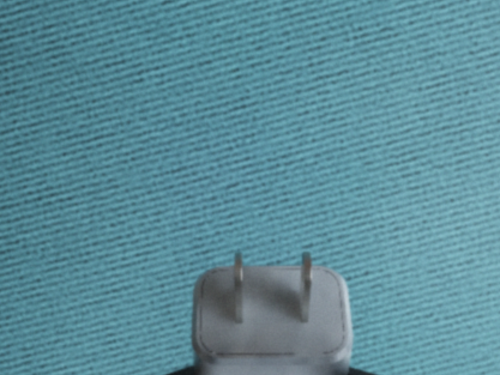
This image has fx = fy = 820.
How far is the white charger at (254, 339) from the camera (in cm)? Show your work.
Real size ≈ 3.1 cm
Endpoints: (190, 339), (352, 339)
Size in the image = 352 - 190 = 162 px
Distance = focal length * real size / size in the image = 820 * 3.1 / 162 = 15.7 cm
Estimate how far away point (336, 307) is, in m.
0.162
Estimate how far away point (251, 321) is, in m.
0.160
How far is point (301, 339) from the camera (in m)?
0.157
